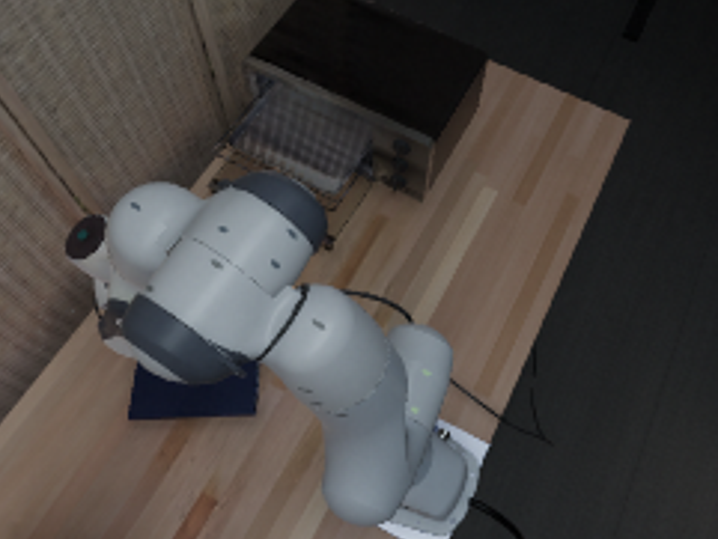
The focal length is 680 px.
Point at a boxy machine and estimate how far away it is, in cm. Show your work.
Location: (364, 102)
Endpoints: (241, 67), (441, 169)
Apparent size = sqrt((441 - 241)**2 + (169 - 67)**2) = 225 px
Actual size ~ 43.3 cm
Depth = focal length * actual size / apparent size = 680 * 43.3 / 225 = 130.9 cm
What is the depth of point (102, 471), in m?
1.126
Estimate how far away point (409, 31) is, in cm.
135.7
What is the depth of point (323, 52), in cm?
131.1
